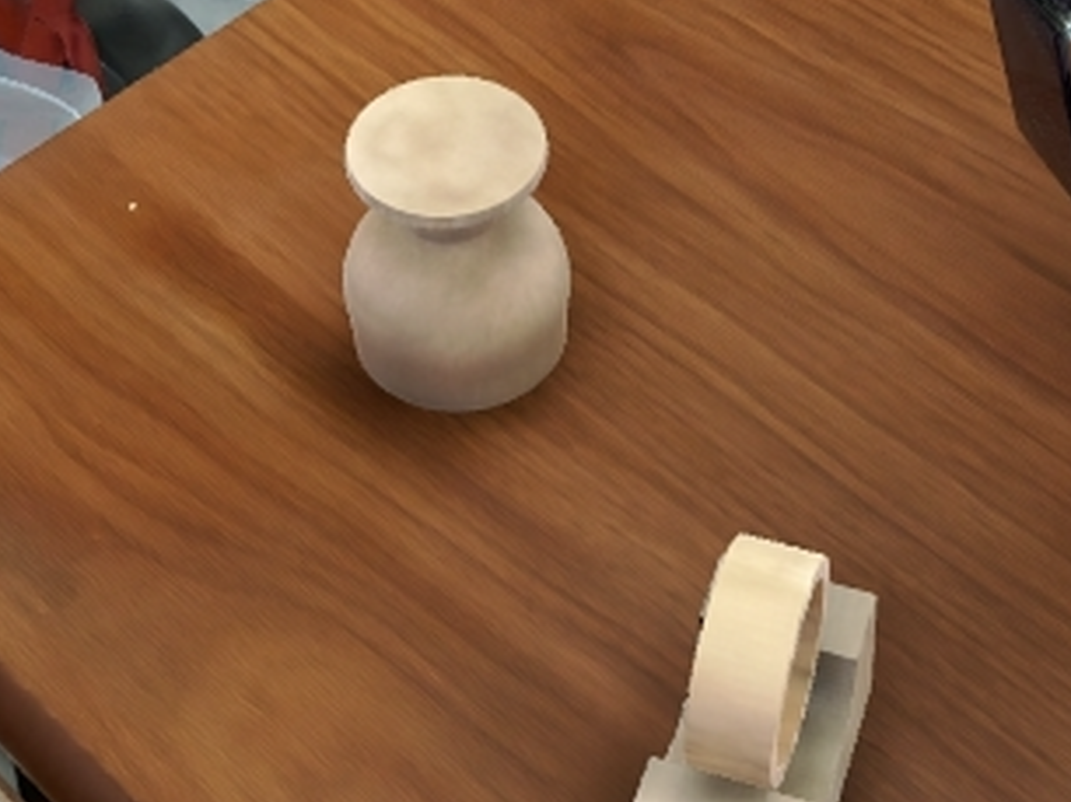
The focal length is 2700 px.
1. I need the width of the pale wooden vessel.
About 4.5 centimetres.
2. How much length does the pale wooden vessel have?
About 7.1 centimetres.
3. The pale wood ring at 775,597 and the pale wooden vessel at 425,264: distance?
About 12.4 centimetres.
